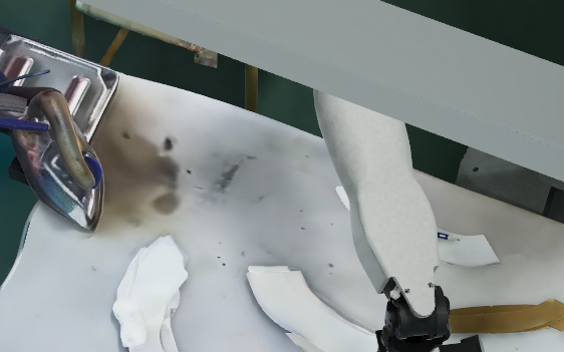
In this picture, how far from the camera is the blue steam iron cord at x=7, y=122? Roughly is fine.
2.5 metres, roughly.

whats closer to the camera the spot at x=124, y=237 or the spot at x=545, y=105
Should be the spot at x=545, y=105.

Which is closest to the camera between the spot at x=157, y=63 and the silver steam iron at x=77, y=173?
Closer: the silver steam iron at x=77, y=173

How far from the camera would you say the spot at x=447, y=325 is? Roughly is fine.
It's about 2.3 metres away.

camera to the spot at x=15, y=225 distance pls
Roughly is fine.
The spot at x=15, y=225 sits about 3.5 metres away.

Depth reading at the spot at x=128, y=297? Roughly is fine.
It's roughly 2.5 metres from the lens.

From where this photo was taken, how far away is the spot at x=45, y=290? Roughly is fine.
I'd estimate 2.5 metres.

